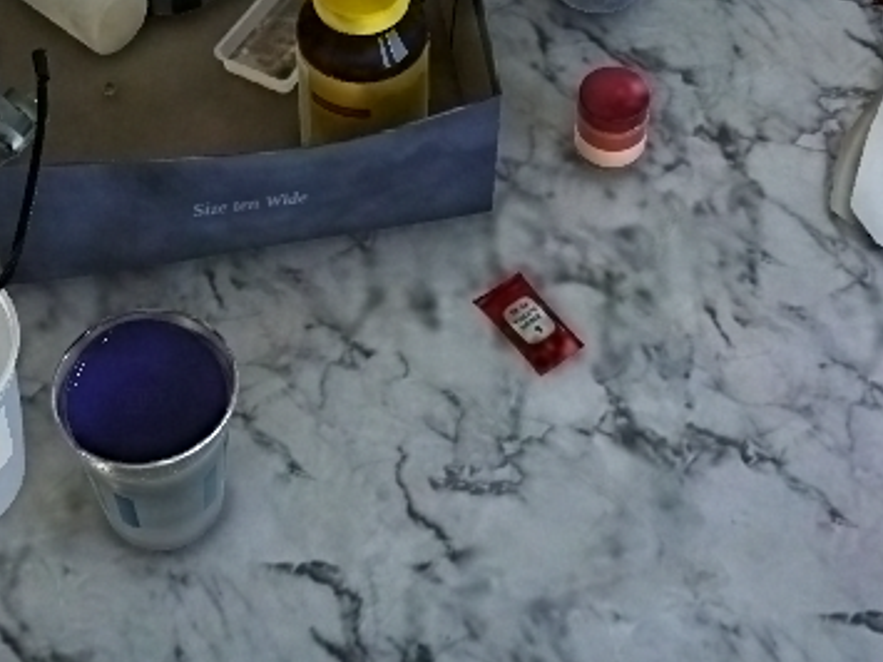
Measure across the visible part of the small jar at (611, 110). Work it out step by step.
Physical size ≈ 6.6 cm
Edge pixels: (611, 67), (611, 171)
Apparent size = 171 - 67 = 104 px
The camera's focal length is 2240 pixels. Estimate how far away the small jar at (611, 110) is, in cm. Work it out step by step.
Distance from the camera = focal length * physical size / apparent size = 2240 * 6.6 / 104 = 142.2 cm
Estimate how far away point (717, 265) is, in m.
1.352
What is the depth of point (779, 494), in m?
1.253
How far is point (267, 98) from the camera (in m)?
1.441
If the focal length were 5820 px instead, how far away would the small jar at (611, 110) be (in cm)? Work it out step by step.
Distance from the camera = focal length * physical size / apparent size = 5820 * 6.6 / 104 = 369.3 cm
